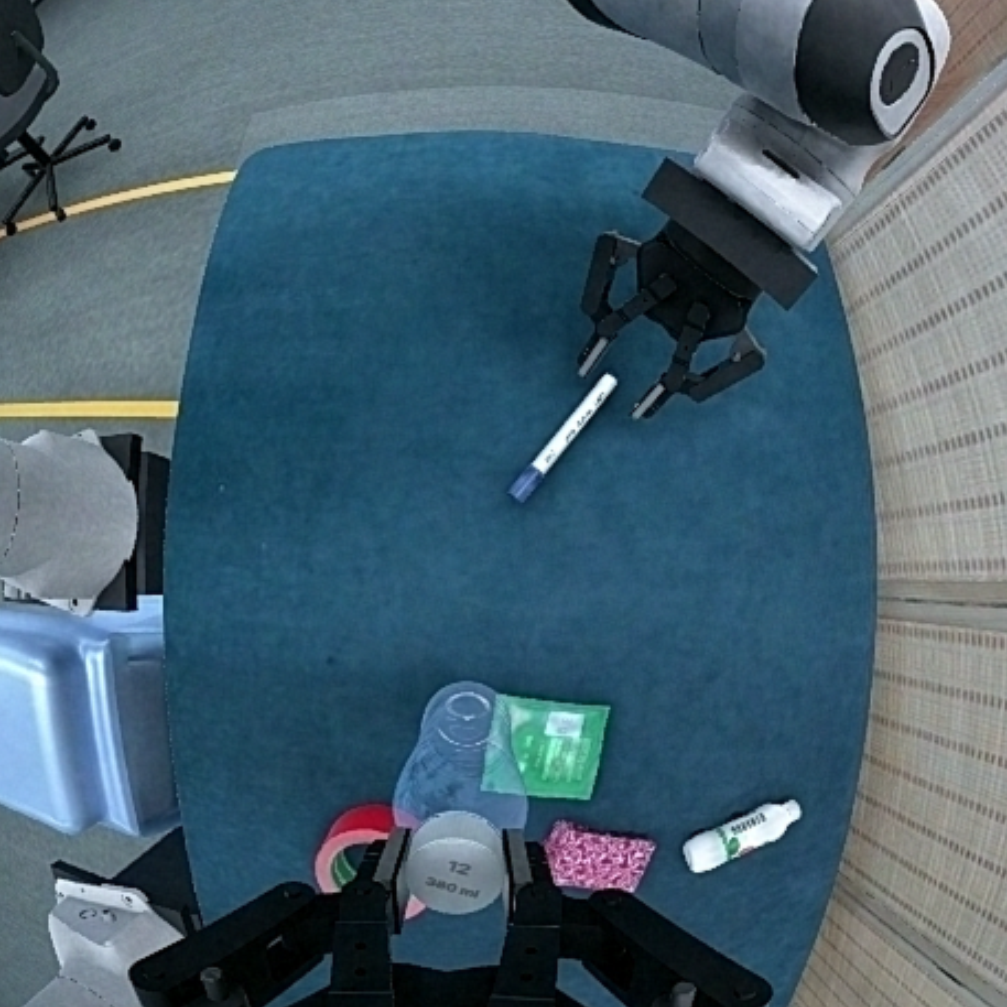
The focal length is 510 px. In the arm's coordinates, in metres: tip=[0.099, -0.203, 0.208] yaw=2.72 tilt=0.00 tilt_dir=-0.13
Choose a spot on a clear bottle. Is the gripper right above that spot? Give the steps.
Clear bottle: pixel (463, 737)
Where the gripper would land: (466, 722)
Gap right in the image ≈ 0.002 m
Gap up in the image ≈ 0.028 m (measured parallel to the ground, though from here the point appears below the landing spot)
Image right, in the arm's axes = (cos(yaw), sin(yaw)) = (cos(2.72), sin(2.72)) = (-0.912, 0.409)
Image up, in the arm's axes = (-sin(yaw), cos(yaw)) = (-0.409, -0.912)
Move = gap right * image right + gap up * image up = 0.002 * (-0.912, 0.409) + 0.028 * (-0.409, -0.912) = (-0.013, -0.025) m
Target = tip + move = (0.099, -0.203) + (-0.013, -0.025) = (0.086, -0.228) m
Distance to move = sqrt((-0.013)^2 + (-0.025)^2) = 0.028 m
Lined up (within 0.02 m)? 0.028 >= 0.02, so no
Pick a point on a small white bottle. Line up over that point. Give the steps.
Small white bottle: pixel (752, 825)
Where the gripper would land: (466, 722)
Gap right in the image ≈ 0.258 m
Gap up in the image ≈ -0.144 m
Image right, in the arm's axes = (cos(yaw), sin(yaw)) = (cos(2.72), sin(2.72)) = (-0.912, 0.409)
Image up, in the arm's axes = (-sin(yaw), cos(yaw)) = (-0.409, -0.912)
Move = gap right * image right + gap up * image up = 0.258 * (-0.912, 0.409) + (-0.144) * (-0.409, -0.912) = (-0.176, 0.237) m
Target = tip + move = (0.099, -0.203) + (-0.176, 0.237) = (-0.077, 0.034) m
Distance to move = sqrt((-0.176)^2 + 0.237^2) = 0.295 m
Lined up to begin with (within 0.02 m)? 0.295 >= 0.02, so no
